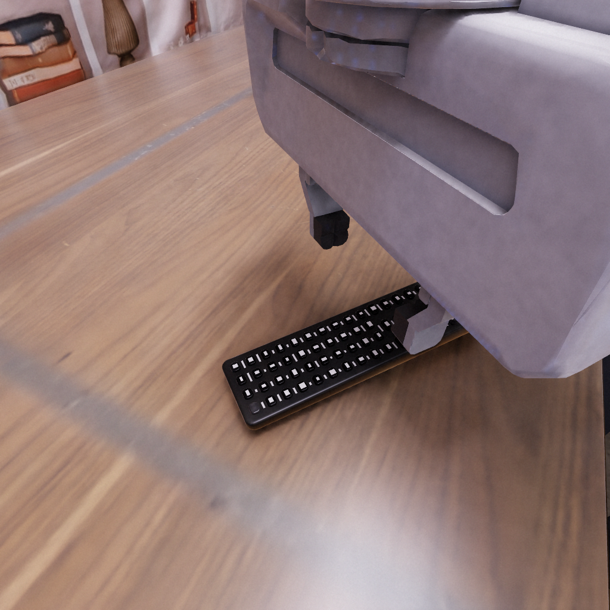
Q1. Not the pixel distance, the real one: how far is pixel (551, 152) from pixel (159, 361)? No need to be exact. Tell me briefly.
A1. roughly 9 inches

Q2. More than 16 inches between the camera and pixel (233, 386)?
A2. no

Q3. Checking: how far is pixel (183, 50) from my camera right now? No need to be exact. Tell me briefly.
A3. 30 inches, roughly.

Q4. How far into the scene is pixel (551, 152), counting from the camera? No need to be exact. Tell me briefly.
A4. Pixel (551, 152) sits about 3 inches away.

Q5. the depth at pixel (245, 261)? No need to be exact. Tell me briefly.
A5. Its depth is about 12 inches.

